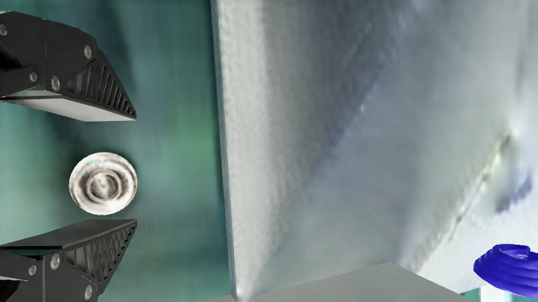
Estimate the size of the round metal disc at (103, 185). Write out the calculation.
Real size ~ 3.5 cm
Opposite edges: (103, 152), (103, 214)
Apparent size = 214 - 152 = 62 px
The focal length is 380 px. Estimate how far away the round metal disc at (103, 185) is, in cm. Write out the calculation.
Depth = focal length * real size / apparent size = 380 * 3.5 / 62 = 21.5 cm
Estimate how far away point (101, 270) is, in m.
0.161
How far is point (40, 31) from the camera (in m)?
0.124
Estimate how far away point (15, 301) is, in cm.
11.0
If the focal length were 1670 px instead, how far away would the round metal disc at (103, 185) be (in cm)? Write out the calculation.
Depth = focal length * real size / apparent size = 1670 * 3.5 / 62 = 94.3 cm
